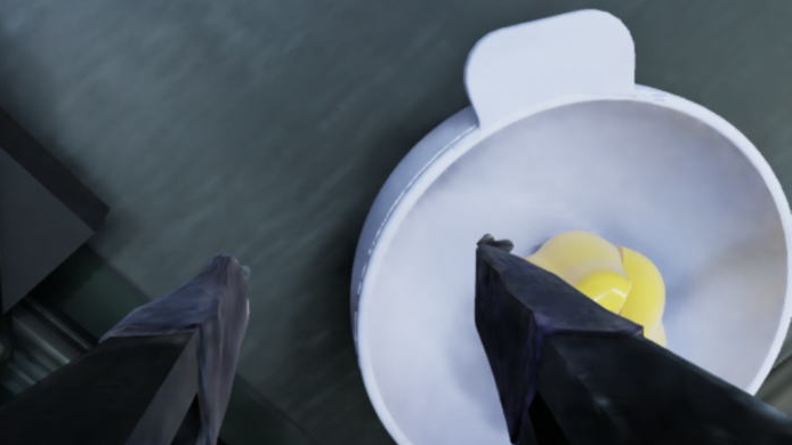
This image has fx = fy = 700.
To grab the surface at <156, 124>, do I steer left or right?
left
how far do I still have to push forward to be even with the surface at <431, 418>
4.1 cm
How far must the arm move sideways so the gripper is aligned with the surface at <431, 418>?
right: 2.2 cm
